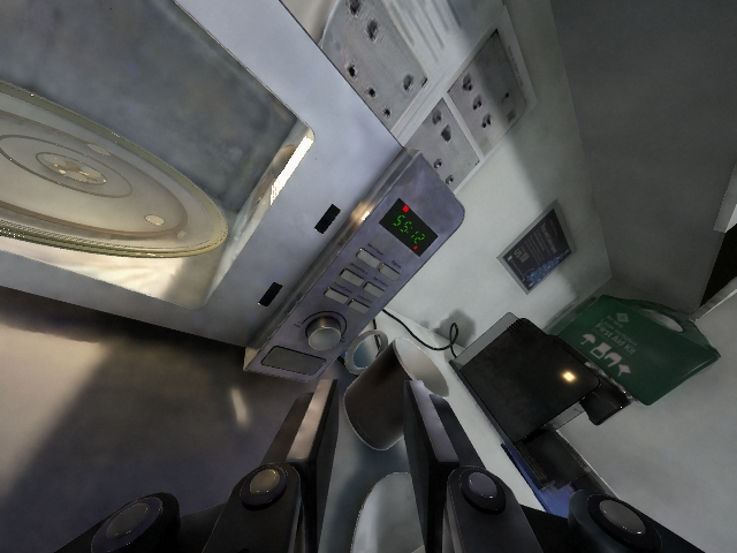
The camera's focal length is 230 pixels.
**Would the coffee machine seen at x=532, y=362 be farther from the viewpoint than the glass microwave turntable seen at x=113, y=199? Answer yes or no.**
Yes.

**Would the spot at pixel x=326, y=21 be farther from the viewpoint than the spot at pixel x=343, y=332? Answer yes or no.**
Yes.

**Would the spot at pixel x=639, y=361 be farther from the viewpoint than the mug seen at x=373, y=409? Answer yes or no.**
Yes.

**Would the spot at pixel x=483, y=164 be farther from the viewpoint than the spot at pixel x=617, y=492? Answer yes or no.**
No.

